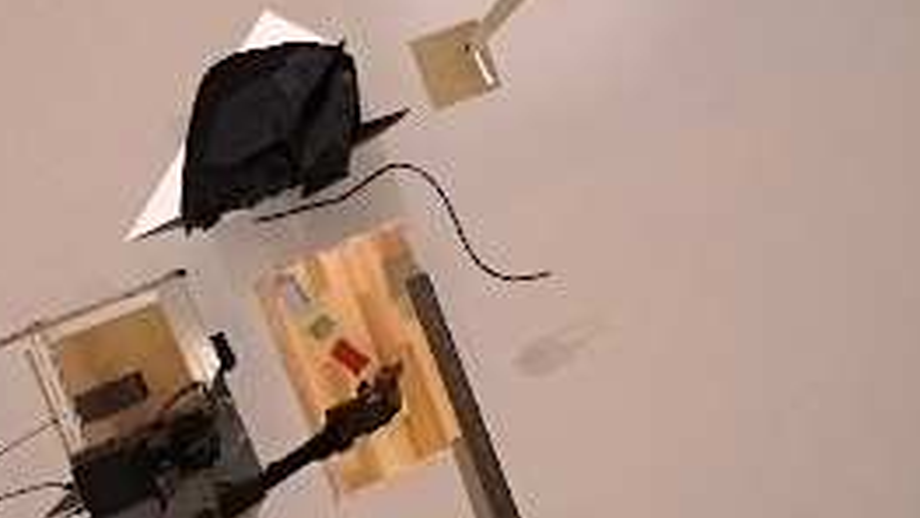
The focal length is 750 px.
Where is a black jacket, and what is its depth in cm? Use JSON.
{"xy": [243, 152], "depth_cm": 122.5}
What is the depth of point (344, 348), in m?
1.245
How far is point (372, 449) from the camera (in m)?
1.279
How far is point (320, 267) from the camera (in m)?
1.270
